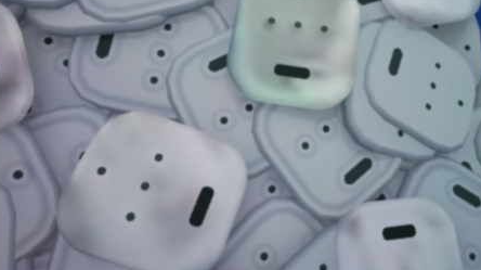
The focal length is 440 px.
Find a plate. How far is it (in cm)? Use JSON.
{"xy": [171, 205], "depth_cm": 9.5}
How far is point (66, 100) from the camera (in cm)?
10.2
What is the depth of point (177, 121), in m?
0.106
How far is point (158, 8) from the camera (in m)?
0.105
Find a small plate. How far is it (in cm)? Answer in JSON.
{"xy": [283, 50], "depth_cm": 10.8}
